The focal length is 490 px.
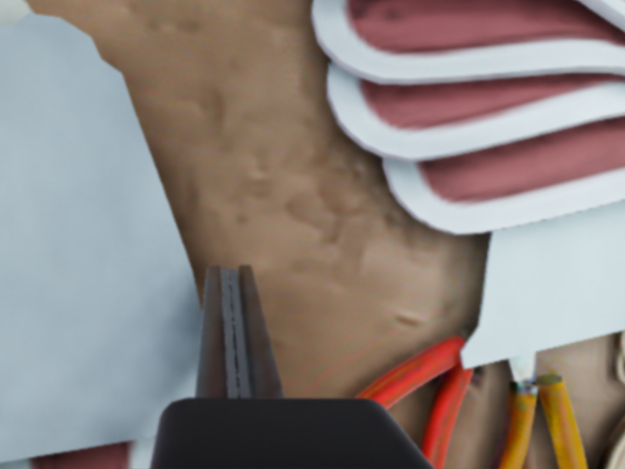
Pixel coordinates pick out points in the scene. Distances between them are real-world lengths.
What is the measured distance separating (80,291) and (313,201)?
0.088 metres

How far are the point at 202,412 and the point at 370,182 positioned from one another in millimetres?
148

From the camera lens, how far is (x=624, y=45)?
0.190 meters

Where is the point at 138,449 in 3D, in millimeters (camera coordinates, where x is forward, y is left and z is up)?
(138, 54, -65)

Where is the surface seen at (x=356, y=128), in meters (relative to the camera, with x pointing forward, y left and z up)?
(0.171, -0.011, 0.036)

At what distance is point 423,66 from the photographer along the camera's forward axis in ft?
0.550

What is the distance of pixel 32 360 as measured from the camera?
11.0 centimetres

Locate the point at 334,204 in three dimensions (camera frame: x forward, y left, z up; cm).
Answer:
(18.1, -0.4, 1.1)

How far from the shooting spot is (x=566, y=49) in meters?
0.180

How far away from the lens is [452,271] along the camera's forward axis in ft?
0.650

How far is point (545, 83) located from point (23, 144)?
0.167 meters

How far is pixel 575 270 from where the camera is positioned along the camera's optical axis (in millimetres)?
207

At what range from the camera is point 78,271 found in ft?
0.385

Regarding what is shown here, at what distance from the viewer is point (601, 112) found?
0.185 m

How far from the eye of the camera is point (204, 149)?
0.162 m

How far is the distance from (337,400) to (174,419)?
0.055 ft
